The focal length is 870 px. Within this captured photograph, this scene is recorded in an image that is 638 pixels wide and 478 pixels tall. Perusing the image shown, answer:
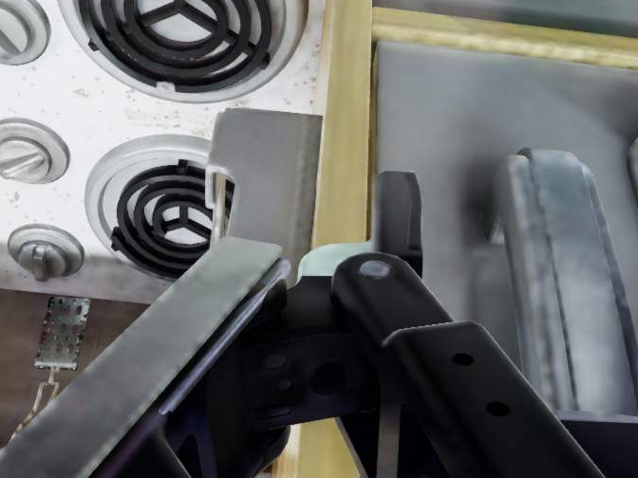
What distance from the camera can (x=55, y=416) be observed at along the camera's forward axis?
0.286 feet

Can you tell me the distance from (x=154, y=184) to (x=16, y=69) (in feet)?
0.352

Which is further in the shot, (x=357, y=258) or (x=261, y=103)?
(x=261, y=103)

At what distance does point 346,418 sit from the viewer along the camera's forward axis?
12.9 centimetres

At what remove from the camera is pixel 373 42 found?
271 millimetres

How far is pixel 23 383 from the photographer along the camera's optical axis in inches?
24.03

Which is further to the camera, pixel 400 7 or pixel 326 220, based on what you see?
pixel 400 7

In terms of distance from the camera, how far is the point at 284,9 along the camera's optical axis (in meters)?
0.465

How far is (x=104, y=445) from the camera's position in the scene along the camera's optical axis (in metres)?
0.083

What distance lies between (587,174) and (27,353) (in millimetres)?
522

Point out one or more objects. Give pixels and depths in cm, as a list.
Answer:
- spatula [57,319]: 57.4 cm

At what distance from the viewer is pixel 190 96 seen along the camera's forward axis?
0.507 m

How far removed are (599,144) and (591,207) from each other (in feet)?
0.227

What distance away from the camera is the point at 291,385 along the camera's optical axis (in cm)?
12.1

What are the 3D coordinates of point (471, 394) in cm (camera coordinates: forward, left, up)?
(9.0, -1.6, -1.6)

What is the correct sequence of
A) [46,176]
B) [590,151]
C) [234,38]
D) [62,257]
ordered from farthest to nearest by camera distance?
[62,257] → [46,176] → [234,38] → [590,151]

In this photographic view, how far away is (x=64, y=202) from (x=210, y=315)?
51.6cm

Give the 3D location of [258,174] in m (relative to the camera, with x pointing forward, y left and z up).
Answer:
(0.239, 0.017, 0.018)
